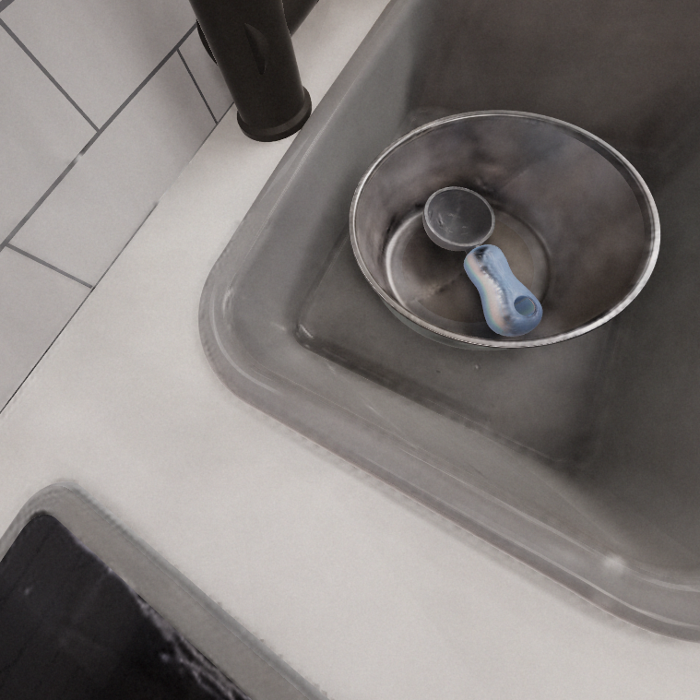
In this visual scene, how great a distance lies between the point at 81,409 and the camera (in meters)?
0.12

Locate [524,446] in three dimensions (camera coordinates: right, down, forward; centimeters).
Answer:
(7.5, 3.9, 16.5)

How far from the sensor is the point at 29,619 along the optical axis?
101 millimetres

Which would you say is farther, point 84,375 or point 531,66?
point 531,66

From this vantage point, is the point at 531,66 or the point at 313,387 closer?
the point at 313,387

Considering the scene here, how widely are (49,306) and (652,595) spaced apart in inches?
7.84

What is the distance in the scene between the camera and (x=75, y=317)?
128 millimetres

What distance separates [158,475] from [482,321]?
0.514 ft

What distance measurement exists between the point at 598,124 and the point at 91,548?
30.1 cm

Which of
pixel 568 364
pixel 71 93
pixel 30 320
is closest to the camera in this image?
pixel 71 93

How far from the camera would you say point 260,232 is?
12.5 centimetres

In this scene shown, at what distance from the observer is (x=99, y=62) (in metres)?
0.09

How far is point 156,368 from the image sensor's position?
120 mm

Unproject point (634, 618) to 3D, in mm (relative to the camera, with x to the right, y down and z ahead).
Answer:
(62, 58, 92)

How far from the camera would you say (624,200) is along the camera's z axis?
14.4 cm

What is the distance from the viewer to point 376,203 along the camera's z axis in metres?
0.17

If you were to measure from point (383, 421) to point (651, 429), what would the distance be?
0.10 metres
